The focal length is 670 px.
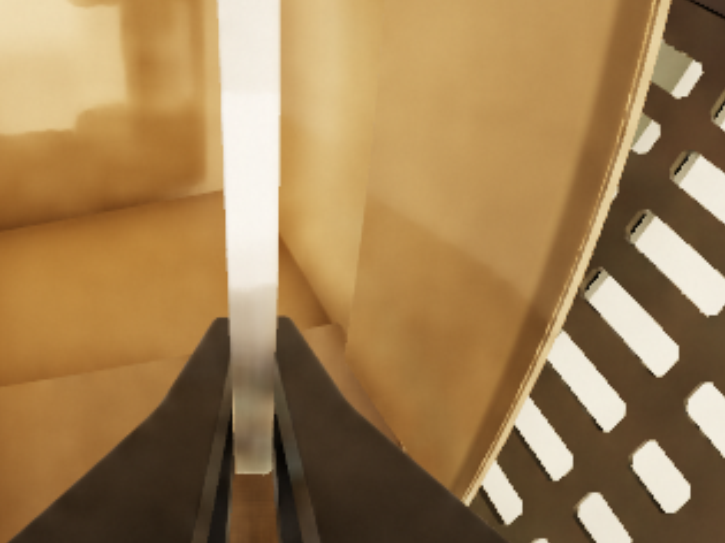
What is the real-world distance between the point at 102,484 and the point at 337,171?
0.318ft

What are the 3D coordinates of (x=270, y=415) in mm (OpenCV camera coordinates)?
(-14, 23, 104)

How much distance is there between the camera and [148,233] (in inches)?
7.30

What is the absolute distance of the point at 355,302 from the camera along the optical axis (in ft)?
0.454

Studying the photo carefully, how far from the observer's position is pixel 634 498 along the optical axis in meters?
0.143

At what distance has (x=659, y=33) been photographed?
62 millimetres

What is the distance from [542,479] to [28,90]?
166 millimetres

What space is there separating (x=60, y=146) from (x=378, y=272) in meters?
0.102

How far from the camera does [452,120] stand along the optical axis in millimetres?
94

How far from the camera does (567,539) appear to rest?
15.2cm

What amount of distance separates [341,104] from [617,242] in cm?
7.8

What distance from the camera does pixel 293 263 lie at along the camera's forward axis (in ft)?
0.599

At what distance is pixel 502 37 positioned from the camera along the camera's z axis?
7.9 cm

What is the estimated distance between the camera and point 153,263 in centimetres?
17.6

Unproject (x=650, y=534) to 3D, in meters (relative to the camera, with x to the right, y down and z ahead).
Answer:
(0.067, 0.060, 0.138)

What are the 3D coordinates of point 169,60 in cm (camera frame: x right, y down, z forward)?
(-5.1, -5.6, 16.8)
